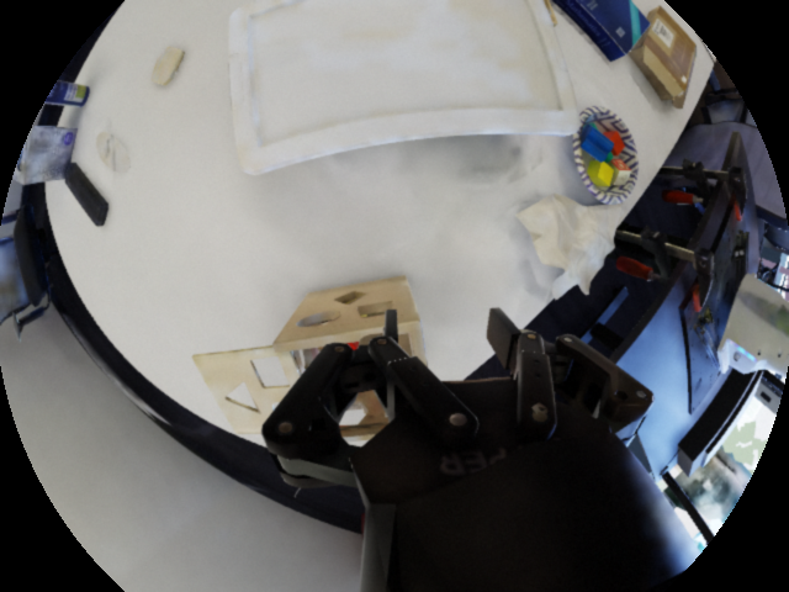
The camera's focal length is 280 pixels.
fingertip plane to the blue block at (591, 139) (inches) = 6.4
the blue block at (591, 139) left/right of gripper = right
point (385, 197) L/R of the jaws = left
